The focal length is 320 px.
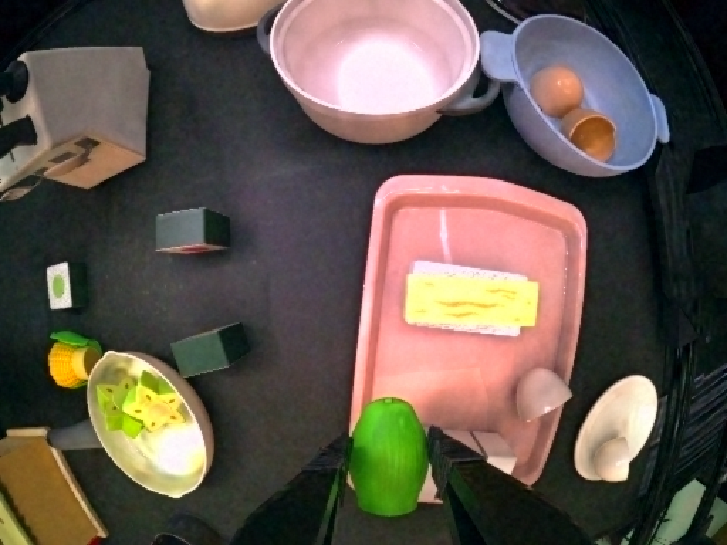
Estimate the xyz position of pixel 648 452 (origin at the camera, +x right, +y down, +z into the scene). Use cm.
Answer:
(28.4, 17.9, 19.7)

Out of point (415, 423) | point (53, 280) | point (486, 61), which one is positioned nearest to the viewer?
point (415, 423)

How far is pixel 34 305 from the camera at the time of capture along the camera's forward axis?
8.18 inches

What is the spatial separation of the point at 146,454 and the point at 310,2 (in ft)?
1.174

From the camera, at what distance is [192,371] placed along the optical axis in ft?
0.543

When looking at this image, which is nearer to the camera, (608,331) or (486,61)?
(486,61)

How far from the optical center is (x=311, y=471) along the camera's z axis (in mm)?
90

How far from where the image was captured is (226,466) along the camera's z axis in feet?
0.669

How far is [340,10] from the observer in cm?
17.1

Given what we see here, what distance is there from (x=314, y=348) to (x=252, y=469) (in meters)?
0.113

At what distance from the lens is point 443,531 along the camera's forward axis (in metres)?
0.201

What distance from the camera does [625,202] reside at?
0.197m

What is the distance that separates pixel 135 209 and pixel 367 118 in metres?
0.189

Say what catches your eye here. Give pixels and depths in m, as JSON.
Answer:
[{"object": "blue pot", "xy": [635, 124], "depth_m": 0.162}, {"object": "green toy corn husk", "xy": [384, 440], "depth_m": 0.107}, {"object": "dark green block", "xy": [182, 232], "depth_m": 0.165}]

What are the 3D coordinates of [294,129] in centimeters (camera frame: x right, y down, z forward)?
(-4.7, -9.7, 20.1)

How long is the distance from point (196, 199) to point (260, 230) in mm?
56

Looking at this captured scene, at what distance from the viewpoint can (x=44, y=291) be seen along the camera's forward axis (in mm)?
207

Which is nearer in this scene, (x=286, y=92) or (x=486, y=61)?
(x=486, y=61)
